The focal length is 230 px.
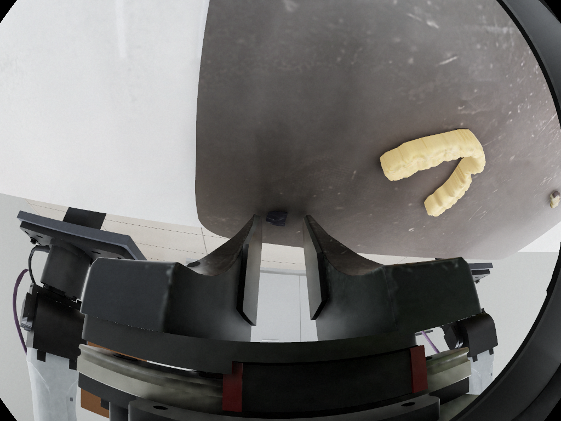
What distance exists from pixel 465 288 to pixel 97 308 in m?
0.065

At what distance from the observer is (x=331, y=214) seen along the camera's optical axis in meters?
0.153

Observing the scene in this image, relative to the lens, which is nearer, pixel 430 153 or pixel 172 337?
pixel 172 337

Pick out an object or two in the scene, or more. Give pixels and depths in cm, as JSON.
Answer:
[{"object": "black articulating paper strip", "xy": [278, 220], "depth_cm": 15.6}, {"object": "yellow dental arch model", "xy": [392, 159], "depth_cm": 10.0}]

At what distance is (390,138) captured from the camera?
98 millimetres

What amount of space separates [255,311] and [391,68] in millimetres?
128

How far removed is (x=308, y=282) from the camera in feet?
0.418

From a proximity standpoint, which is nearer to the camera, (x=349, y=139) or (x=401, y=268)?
(x=401, y=268)

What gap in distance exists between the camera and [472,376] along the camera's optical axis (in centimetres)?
20.2

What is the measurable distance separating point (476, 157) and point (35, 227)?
0.435 m

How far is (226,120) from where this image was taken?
3.63 inches

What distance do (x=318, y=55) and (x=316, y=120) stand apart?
0.029 metres

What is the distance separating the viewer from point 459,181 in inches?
4.22

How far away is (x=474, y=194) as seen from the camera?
13.0 cm

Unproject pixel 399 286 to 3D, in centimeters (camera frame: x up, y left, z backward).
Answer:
(-1.2, -1.9, -3.2)

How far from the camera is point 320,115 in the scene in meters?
0.091

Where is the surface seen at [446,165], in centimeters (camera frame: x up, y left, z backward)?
(2.6, -9.7, -10.9)

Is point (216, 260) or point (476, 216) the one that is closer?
point (216, 260)
